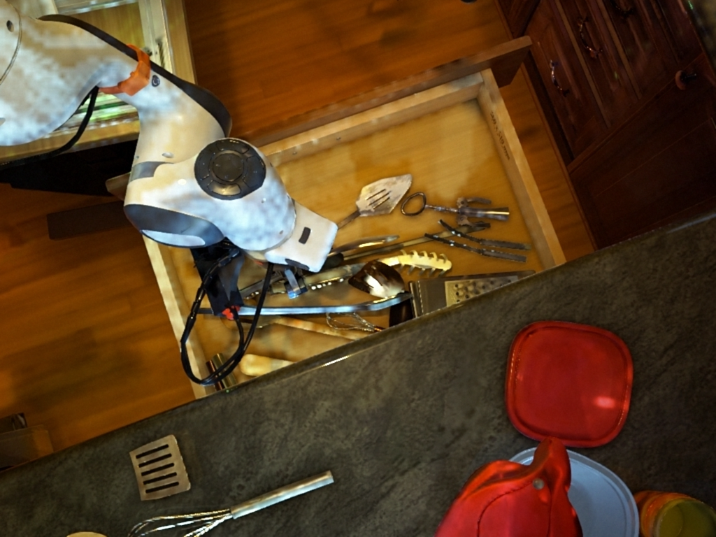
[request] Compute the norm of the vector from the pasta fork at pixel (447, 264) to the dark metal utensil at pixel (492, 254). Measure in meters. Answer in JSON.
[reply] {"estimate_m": 0.082}
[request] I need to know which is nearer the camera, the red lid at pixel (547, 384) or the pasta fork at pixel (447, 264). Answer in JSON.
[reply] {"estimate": "red lid"}
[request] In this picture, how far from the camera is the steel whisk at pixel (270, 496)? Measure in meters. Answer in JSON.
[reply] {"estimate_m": 0.871}
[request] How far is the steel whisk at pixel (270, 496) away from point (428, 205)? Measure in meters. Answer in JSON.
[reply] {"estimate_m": 0.501}
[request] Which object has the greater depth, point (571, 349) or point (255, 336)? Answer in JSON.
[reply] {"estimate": "point (255, 336)"}
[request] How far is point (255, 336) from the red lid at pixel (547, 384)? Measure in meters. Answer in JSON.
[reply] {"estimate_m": 0.453}
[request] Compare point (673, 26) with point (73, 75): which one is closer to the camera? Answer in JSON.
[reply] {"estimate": "point (73, 75)"}
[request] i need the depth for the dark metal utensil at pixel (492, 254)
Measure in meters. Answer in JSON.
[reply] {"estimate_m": 1.081}
